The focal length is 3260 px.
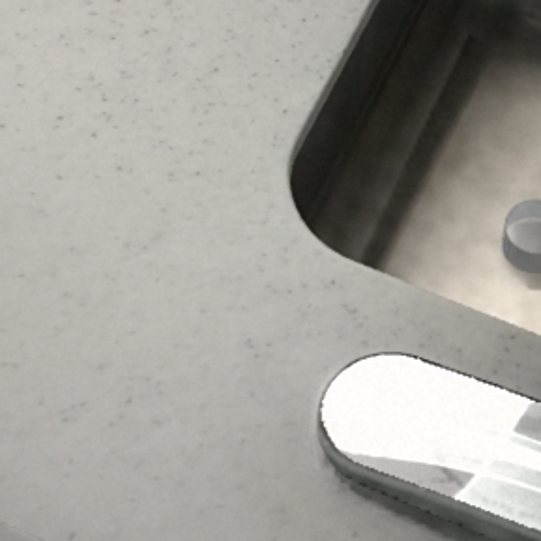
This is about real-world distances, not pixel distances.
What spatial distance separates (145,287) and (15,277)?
53 millimetres

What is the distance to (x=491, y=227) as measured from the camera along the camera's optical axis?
150.5cm

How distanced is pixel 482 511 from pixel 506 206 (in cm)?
28.5

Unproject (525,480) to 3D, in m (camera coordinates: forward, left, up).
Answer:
(1.258, -0.098, -0.081)

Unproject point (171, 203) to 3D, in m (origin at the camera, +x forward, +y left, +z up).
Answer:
(1.341, 0.041, 0.028)

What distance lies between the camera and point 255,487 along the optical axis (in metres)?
1.277

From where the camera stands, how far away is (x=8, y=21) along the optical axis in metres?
1.385

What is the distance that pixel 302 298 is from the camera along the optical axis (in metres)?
1.319

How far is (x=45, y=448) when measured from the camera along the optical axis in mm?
1286

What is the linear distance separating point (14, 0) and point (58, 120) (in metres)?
0.064

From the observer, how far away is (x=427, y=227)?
4.935ft

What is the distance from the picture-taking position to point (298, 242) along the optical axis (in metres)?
1.332

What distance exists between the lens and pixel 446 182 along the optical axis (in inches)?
59.69

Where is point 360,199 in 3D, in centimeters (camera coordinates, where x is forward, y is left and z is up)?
(150.0, -4.1, 3.3)

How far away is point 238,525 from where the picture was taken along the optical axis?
127.0 cm
